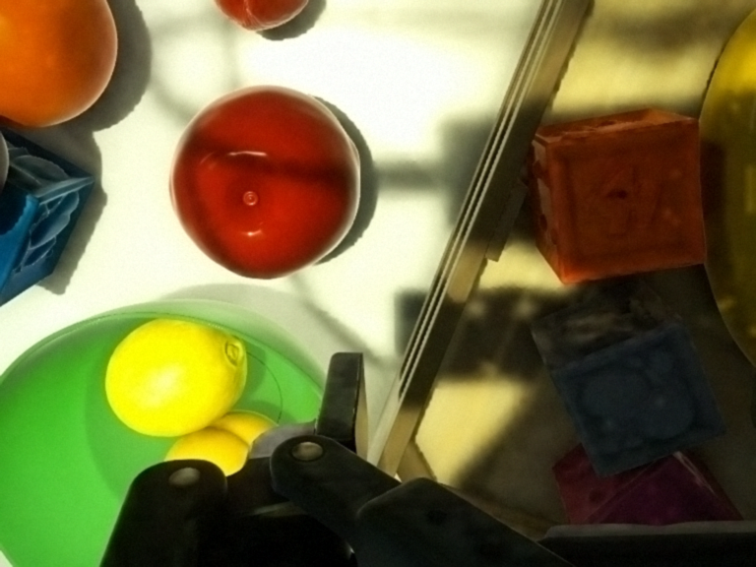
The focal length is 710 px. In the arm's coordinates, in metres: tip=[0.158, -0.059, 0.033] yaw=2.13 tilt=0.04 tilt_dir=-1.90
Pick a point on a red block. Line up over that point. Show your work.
Red block: at (606, 220)
Spot straight below the gripper: (497, 249)
Gap right in the image ~ 0.040 m
Gap up in the image ~ 0.010 m
Image right, in the arm's axes = (cos(yaw), sin(yaw)) = (cos(2.13), sin(2.13)) = (-0.531, 0.848)
Image up, in the arm's axes = (-sin(yaw), cos(yaw)) = (-0.848, -0.531)
Move = gap right * image right + gap up * image up = 0.040 * (-0.531, 0.848) + 0.010 * (-0.848, -0.531) = (-0.030, 0.029) m
Goal = tip + move = (0.158, -0.059) + (-0.030, 0.029) = (0.128, -0.030) m
Distance to move = sqrt((-0.030)**2 + 0.029**2) = 0.042 m
Lined up before moving (within 0.02 m)? 0.042 >= 0.02, so no
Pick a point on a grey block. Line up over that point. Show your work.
Grey block: at (622, 375)
Spot straight below the gripper: (497, 249)
Gap right in the image ~ 0.049 m
Gap up in the image ~ -0.052 m
Image right, in the arm's axes = (cos(yaw), sin(yaw)) = (cos(2.13), sin(2.13)) = (-0.531, 0.848)
Image up, in the arm's axes = (-sin(yaw), cos(yaw)) = (-0.848, -0.531)
Move = gap right * image right + gap up * image up = 0.049 * (-0.531, 0.848) + (-0.052) * (-0.848, -0.531) = (0.018, 0.069) m
Goal = tip + move = (0.158, -0.059) + (0.018, 0.069) = (0.176, 0.010) m
Distance to move = sqrt(0.018**2 + 0.069**2) = 0.071 m
Lined up before moving (within 0.02 m)? 0.071 >= 0.02, so no
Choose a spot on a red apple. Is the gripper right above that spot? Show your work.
Red apple: at (272, 172)
Spot straight below the gripper: (497, 249)
Gap right in the image ~ -0.080 m
Gap up in the image ~ 0.034 m
Image right, in the arm's axes = (cos(yaw), sin(yaw)) = (cos(2.13), sin(2.13)) = (-0.531, 0.848)
Image up, in the arm's axes = (-sin(yaw), cos(yaw)) = (-0.848, -0.531)
Move = gap right * image right + gap up * image up = -0.080 * (-0.531, 0.848) + 0.034 * (-0.848, -0.531) = (0.014, -0.086) m
Goal = tip + move = (0.158, -0.059) + (0.014, -0.086) = (0.172, -0.145) m
Distance to move = sqrt(0.014**2 + (-0.086)**2) = 0.087 m
Lined up (within 0.02 m)? 0.087 >= 0.02, so no
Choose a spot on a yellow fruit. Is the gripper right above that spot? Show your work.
Yellow fruit: at (151, 396)
Spot straight below the gripper: (497, 249)
Gap right in the image ~ -0.140 m
Gap up in the image ~ -0.058 m
Image right, in the arm's axes = (cos(yaw), sin(yaw)) = (cos(2.13), sin(2.13)) = (-0.531, 0.848)
Image up, in the arm's axes = (-sin(yaw), cos(yaw)) = (-0.848, -0.531)
Move = gap right * image right + gap up * image up = -0.140 * (-0.531, 0.848) + (-0.058) * (-0.848, -0.531) = (0.124, -0.088) m
Goal = tip + move = (0.158, -0.059) + (0.124, -0.088) = (0.282, -0.147) m
Distance to move = sqrt(0.124**2 + (-0.088)**2) = 0.152 m
Lined up (within 0.02 m)? 0.152 >= 0.02, so no
